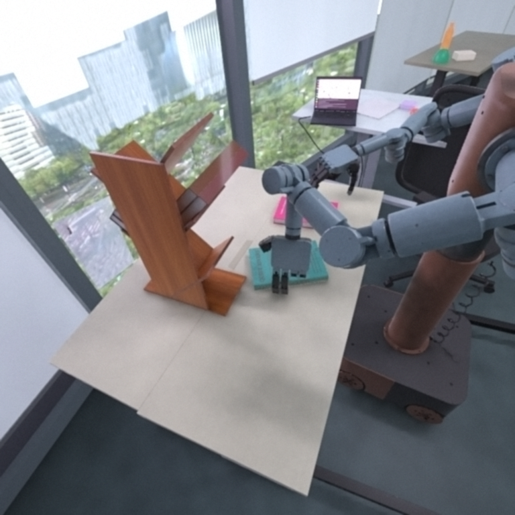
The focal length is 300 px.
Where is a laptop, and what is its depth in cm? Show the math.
Position in the image: (343, 88)
Edges: (332, 125), (339, 76)
Size in pixels = √((339 - 332)² + (125 - 76)²) = 49 px
True size ≈ 30.7 cm
Depth = focal length × true size / size in pixels = 300 × 30.7 / 49 = 188.0 cm
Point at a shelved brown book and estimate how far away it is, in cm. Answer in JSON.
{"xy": [209, 174], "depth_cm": 68.7}
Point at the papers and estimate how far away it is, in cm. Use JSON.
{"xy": [379, 106], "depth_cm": 195.8}
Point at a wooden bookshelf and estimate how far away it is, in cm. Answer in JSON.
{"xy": [152, 207], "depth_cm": 68.5}
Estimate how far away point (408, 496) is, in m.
1.232
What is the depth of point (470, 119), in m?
1.071
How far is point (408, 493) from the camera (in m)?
1.239
